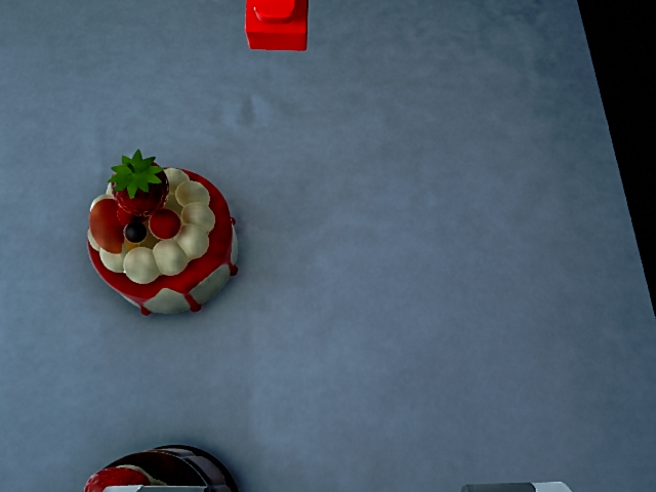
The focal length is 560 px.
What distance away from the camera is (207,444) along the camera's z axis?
245 millimetres

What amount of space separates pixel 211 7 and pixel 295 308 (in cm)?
20.3

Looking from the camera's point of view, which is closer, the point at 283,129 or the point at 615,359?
the point at 615,359

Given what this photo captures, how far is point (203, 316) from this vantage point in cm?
26.8

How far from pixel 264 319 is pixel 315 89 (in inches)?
5.50

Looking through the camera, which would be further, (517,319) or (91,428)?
(517,319)

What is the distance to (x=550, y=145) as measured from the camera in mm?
311

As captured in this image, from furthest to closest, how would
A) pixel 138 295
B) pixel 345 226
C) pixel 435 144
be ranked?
1. pixel 435 144
2. pixel 345 226
3. pixel 138 295

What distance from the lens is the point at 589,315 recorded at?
271 millimetres

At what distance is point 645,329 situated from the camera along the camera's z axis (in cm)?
26.9

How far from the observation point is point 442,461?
243 millimetres

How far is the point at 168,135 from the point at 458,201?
163 mm

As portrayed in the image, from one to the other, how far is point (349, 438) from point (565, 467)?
95mm

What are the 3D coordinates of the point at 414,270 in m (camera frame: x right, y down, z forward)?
(0.043, 0.012, 0.279)

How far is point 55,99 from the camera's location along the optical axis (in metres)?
0.318

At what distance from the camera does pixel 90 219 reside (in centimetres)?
22.6

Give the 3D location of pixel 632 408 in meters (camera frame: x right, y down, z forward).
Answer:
(0.138, 0.074, 0.254)

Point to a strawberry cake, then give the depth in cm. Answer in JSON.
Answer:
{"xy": [164, 221], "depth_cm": 23.2}
